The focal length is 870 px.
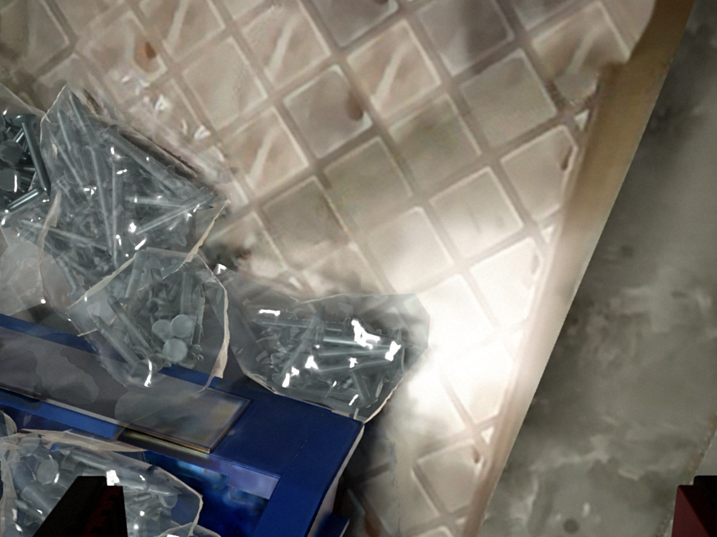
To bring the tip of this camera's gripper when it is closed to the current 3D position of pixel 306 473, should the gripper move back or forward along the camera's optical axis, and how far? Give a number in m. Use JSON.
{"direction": "forward", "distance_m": 0.076}

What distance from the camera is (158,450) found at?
23.4 cm

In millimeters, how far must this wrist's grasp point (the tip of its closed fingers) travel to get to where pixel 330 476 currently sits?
79

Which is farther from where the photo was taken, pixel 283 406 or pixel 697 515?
pixel 283 406

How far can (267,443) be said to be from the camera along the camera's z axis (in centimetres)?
23.8

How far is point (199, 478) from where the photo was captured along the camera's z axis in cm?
31.3

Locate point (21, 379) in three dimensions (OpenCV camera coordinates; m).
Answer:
(-0.094, 0.031, 0.246)

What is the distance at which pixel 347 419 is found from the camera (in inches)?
10.03

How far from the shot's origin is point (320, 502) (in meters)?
0.22

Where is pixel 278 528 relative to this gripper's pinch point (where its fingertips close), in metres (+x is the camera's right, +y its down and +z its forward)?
(-0.027, 0.025, 0.062)

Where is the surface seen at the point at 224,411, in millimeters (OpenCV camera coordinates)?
(-38, 40, 247)

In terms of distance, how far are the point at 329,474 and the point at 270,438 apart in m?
0.02

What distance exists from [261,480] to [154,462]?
0.335 feet

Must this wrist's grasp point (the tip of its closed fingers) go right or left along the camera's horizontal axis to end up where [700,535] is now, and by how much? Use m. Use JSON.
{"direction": "right", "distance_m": 0.043}

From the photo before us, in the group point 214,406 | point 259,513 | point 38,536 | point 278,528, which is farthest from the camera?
point 259,513

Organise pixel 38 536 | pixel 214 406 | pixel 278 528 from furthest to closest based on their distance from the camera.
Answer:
pixel 214 406 → pixel 278 528 → pixel 38 536

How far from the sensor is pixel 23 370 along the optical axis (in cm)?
25.1

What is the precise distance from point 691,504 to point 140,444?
152mm

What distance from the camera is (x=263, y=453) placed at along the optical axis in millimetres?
234

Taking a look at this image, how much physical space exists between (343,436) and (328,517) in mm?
65

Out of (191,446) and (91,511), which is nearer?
(91,511)

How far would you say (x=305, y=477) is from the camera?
0.746ft

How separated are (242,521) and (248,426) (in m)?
0.08

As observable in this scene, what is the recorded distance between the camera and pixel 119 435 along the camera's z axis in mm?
236

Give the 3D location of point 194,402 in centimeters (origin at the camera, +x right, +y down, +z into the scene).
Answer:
(-4.7, 3.8, 24.9)

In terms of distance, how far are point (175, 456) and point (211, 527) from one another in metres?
0.10

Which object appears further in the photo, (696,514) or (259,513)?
(259,513)
